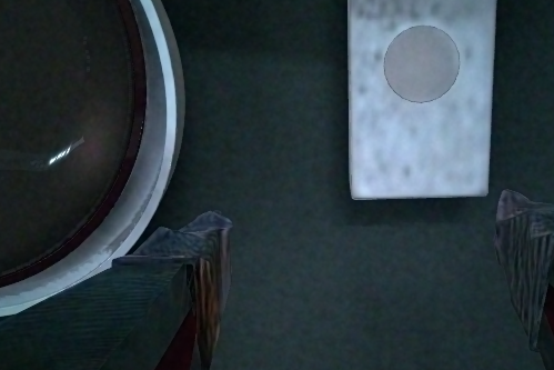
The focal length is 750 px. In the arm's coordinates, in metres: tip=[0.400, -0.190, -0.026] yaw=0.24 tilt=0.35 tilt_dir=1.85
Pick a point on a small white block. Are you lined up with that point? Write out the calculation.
Small white block: at (395, 51)
Spot straight below the gripper: (352, 168)
Offset right in the picture ≈ 0.011 m
Offset up in the picture ≈ 0.029 m
Picture right, in the arm's axes = (cos(yaw), sin(yaw)) = (cos(0.24), sin(0.24)) = (0.971, 0.238)
Picture up, in the arm's axes = (-sin(yaw), cos(yaw)) = (-0.238, 0.971)
Move = offset right × picture right + offset up × picture up = 0.011 × (0.971, 0.238) + 0.029 × (-0.238, 0.971) = (0.004, 0.031) m
New position = tip + move = (0.400, -0.190) + (0.004, 0.031) = (0.404, -0.159) m
Length of the move = √(0.004² + 0.031²) = 0.031 m
Lined up (within 0.02 m)? 0.031 ≥ 0.02, so no
